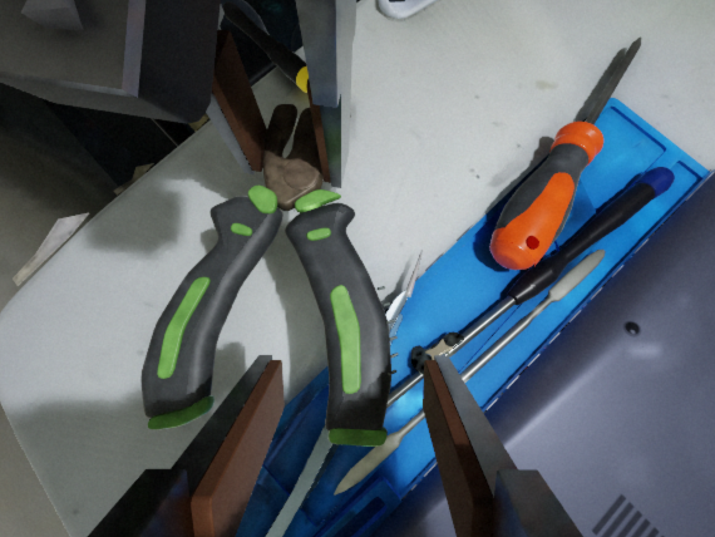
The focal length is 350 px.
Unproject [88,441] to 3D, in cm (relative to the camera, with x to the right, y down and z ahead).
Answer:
(-12.3, 7.9, 16.6)

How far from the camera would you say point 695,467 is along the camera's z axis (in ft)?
0.443

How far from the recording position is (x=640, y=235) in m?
0.177

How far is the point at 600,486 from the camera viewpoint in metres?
0.135

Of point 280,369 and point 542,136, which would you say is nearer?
point 280,369

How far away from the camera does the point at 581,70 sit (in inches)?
7.99

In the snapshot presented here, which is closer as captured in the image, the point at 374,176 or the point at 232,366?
the point at 232,366

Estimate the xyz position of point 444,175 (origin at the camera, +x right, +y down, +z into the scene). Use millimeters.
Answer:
(48, -51, 190)

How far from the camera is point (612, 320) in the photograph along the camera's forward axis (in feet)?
0.497

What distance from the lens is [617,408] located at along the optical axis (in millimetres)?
141

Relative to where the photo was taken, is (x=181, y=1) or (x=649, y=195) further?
(x=649, y=195)

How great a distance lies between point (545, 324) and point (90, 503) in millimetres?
222

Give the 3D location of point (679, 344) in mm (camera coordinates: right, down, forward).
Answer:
(135, 32, 145)

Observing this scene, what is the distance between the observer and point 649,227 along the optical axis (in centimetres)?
17.8

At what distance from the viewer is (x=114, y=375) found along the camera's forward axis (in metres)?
0.172

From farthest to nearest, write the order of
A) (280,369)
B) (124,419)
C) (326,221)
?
(124,419)
(326,221)
(280,369)

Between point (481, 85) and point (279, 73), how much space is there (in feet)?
0.385

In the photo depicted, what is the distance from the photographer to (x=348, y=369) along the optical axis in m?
0.110

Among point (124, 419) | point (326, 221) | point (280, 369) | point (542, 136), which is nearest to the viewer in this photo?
point (280, 369)

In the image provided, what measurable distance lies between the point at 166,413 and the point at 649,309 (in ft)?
0.625

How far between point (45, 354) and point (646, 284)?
0.282 m

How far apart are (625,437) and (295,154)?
169 millimetres

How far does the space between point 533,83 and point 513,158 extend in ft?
0.166
